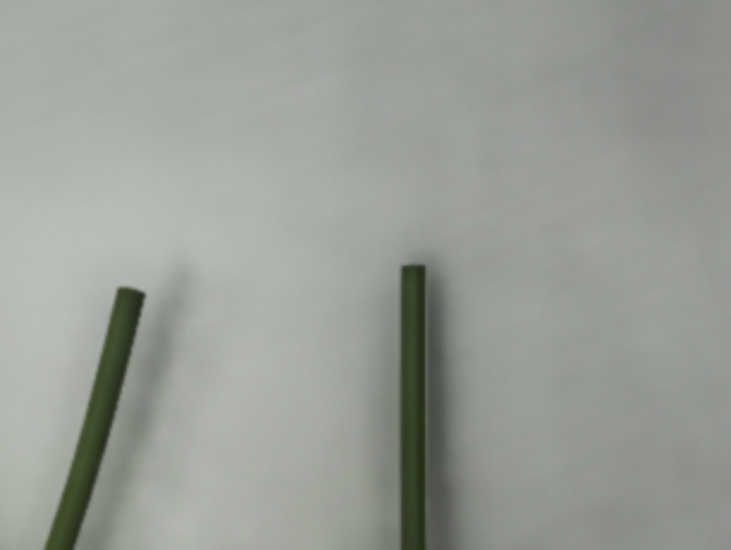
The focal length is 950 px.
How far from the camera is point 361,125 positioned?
184mm

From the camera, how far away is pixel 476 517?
0.617 ft

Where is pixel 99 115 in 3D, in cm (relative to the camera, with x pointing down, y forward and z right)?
(-3.1, 18.8, -5.2)

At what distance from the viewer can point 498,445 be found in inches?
7.36

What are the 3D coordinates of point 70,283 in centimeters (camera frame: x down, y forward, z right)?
(0.1, 19.1, -5.7)

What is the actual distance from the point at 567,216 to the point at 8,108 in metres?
0.111

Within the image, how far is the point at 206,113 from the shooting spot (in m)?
0.186

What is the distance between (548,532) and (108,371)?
0.089 meters

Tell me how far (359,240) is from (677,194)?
0.063 m

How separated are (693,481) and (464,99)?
0.088m

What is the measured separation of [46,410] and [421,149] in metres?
0.090

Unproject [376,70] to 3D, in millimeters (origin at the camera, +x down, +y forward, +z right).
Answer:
(-40, 183, 2)

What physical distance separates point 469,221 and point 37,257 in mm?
85

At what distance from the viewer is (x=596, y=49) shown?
0.180 metres

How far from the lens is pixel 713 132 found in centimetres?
17.9

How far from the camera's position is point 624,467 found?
7.29 inches

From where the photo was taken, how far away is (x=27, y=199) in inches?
7.49

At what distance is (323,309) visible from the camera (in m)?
0.187
